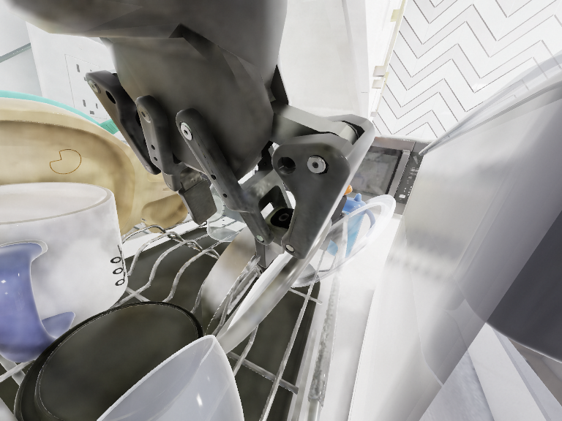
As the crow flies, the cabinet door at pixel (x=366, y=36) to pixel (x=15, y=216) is 38 cm.
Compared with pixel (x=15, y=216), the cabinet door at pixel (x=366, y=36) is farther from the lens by 13 cm.
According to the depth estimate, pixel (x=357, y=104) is 53 cm from the camera.
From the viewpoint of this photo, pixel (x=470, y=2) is 88 cm away.
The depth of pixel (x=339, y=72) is 38 cm.
